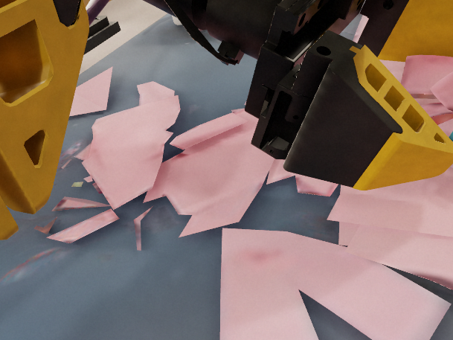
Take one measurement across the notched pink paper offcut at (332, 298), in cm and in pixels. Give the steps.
Physical size ≈ 8.7 cm
Opposite edges: (220, 293), (451, 304)
Size in pixels = √((451 - 220)² + (304 - 293)²) = 231 px
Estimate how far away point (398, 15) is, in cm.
23.9
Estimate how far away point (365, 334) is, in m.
0.148
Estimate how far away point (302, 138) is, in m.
0.183
